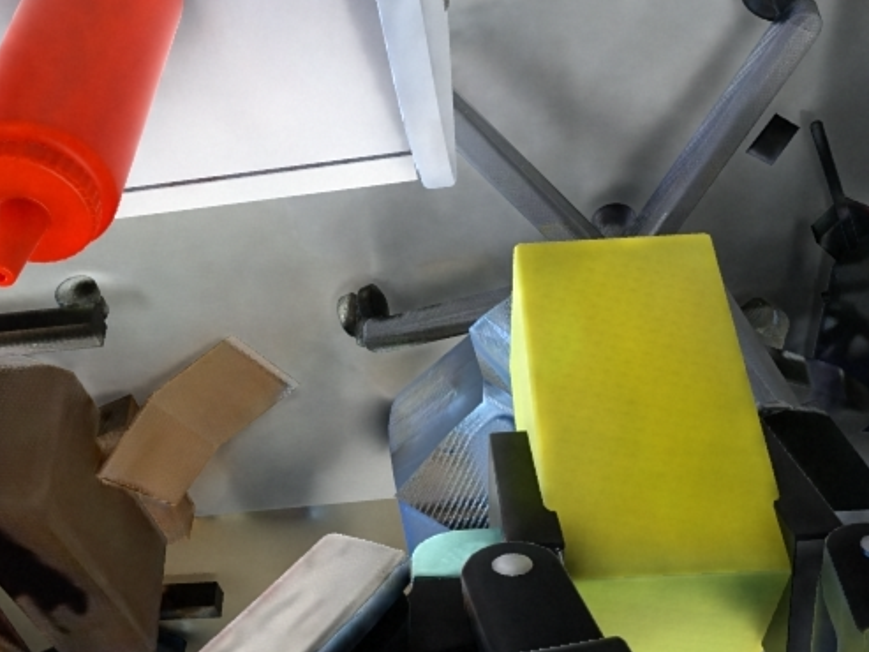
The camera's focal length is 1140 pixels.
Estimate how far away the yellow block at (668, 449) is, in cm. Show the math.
Real size ≈ 3.1 cm
Edges: (539, 484), (761, 425)
Apparent size = √((761 - 539)² + (484 - 425)²) = 230 px
Depth = focal length · real size / apparent size = 1140 · 3.1 / 230 = 15.4 cm
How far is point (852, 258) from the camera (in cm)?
141.1
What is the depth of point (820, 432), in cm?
79.7
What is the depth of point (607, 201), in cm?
140.2
